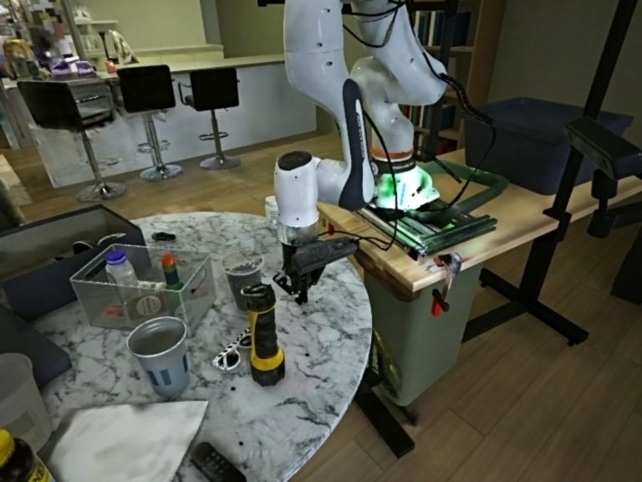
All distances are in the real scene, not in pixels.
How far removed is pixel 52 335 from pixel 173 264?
13.48 inches

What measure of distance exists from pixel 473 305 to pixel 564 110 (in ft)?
3.35

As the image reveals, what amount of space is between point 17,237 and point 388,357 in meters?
1.22

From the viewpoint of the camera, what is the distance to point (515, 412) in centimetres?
146.9

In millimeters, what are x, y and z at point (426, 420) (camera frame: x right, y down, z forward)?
(397, 674, 1446)

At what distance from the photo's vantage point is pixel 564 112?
1362 millimetres

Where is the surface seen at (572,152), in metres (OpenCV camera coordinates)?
(0.665, -0.234, 1.020)

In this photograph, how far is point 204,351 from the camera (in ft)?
2.61

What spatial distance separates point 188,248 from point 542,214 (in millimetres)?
1049

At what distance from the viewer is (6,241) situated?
3.356 ft

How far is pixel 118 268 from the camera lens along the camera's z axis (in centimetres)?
84.7

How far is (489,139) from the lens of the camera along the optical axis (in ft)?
4.36

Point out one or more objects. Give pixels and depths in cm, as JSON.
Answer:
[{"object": "grey cup", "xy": [156, 342], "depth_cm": 71.7}, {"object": "black yellow torch", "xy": [263, 357], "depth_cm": 69.1}, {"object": "white sunglasses", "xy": [226, 362], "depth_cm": 76.2}, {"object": "black remote", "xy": [216, 461], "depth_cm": 58.4}]

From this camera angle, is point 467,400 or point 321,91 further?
point 467,400

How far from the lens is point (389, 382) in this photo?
1484mm

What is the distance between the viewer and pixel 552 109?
4.611 ft

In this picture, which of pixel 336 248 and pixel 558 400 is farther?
pixel 558 400
